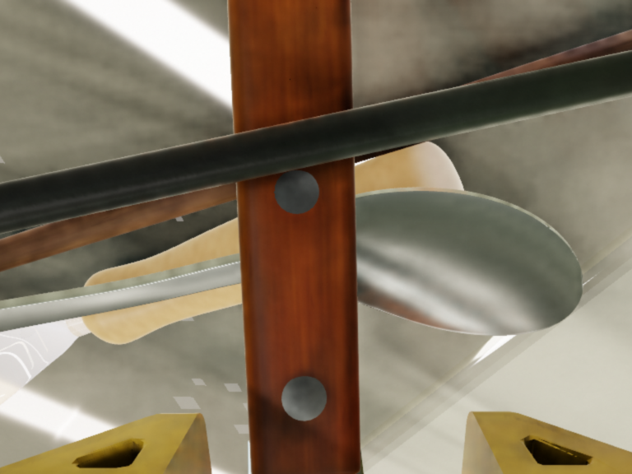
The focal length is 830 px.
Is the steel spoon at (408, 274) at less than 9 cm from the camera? No
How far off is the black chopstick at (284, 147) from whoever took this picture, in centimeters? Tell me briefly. Roughly 9.5 cm.
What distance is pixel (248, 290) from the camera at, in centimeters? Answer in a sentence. The camera is 10.4 cm from pixel (248, 290).
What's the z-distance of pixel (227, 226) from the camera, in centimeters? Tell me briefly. 15.9 cm or so.
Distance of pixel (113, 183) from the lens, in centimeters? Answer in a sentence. Its depth is about 8.8 cm.
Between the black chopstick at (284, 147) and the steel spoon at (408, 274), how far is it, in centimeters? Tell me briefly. 6.1 cm or so.
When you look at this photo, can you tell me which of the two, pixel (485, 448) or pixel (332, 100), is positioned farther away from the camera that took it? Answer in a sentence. Pixel (332, 100) is deeper.
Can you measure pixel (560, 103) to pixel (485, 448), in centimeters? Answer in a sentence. I get 4.9 cm.
